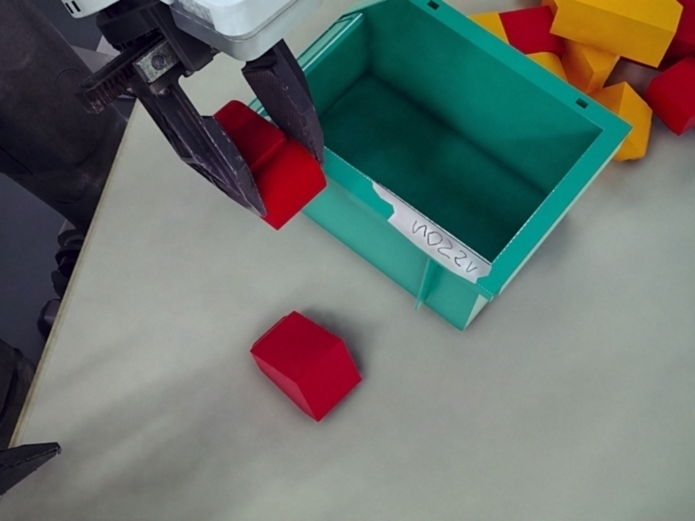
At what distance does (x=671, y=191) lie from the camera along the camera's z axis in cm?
59.6

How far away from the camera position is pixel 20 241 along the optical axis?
1417mm

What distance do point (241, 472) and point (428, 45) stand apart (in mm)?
242

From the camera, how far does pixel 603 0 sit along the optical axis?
57.2cm

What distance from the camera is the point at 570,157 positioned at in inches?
21.67

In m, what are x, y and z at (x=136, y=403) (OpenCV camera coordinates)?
(-0.105, 0.072, 0.527)

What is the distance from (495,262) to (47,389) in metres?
0.231

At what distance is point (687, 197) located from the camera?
0.595 metres

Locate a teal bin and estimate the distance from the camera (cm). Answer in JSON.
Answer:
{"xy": [419, 103], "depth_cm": 61.0}

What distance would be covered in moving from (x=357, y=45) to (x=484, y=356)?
7.34 inches

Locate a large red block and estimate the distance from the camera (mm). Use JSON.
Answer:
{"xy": [307, 373], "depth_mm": 504}

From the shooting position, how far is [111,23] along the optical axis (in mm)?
396

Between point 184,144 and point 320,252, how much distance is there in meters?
0.163

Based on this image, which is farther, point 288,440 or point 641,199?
point 641,199

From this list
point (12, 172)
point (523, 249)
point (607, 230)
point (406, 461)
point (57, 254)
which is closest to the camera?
point (523, 249)

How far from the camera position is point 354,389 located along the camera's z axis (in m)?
0.536

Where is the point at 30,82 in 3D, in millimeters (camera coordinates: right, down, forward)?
(-229, -129, 764)

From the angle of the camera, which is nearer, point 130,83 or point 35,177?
point 130,83

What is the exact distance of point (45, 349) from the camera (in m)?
0.538
